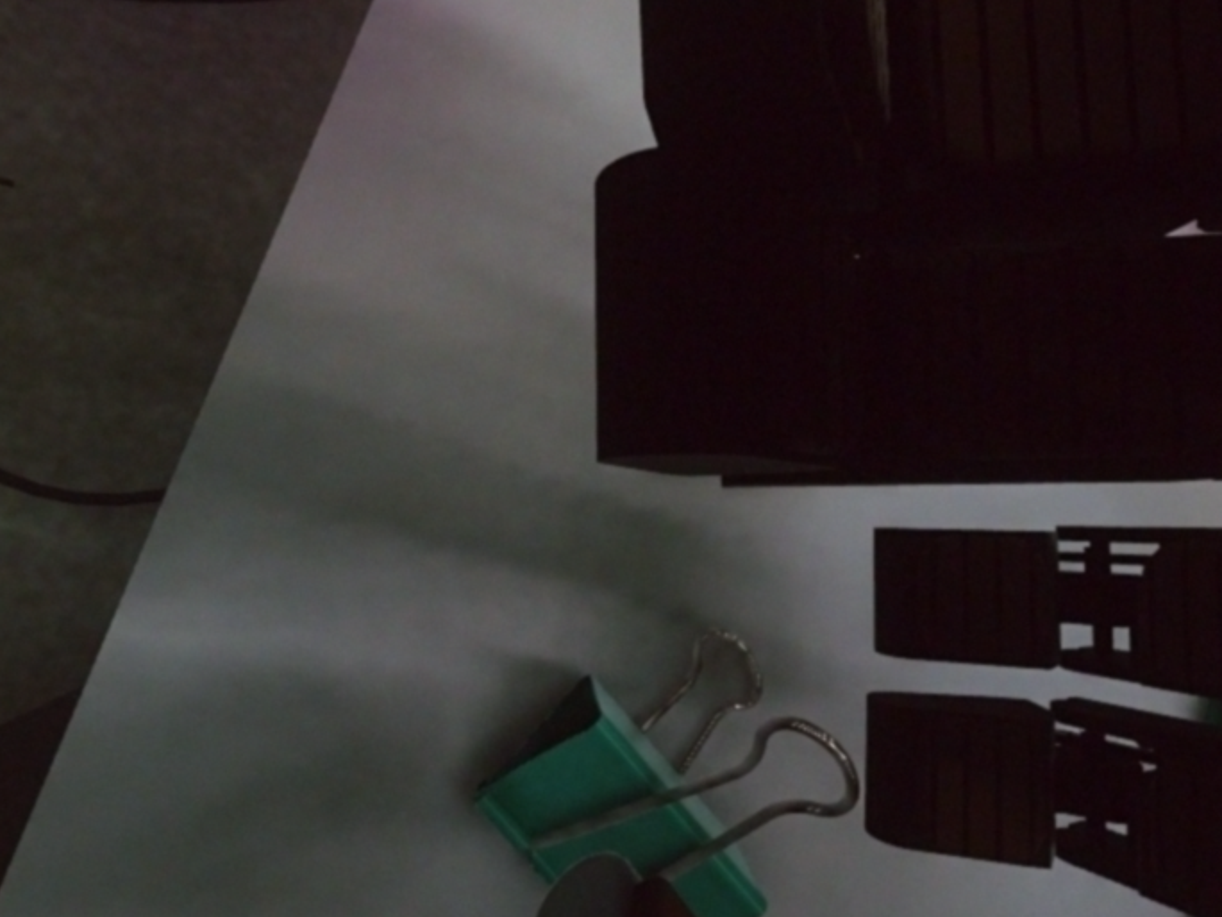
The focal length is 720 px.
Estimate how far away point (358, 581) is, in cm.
11.7
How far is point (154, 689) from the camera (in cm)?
10.3
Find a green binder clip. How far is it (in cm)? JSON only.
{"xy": [535, 799], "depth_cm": 11.4}
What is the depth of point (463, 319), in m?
0.13
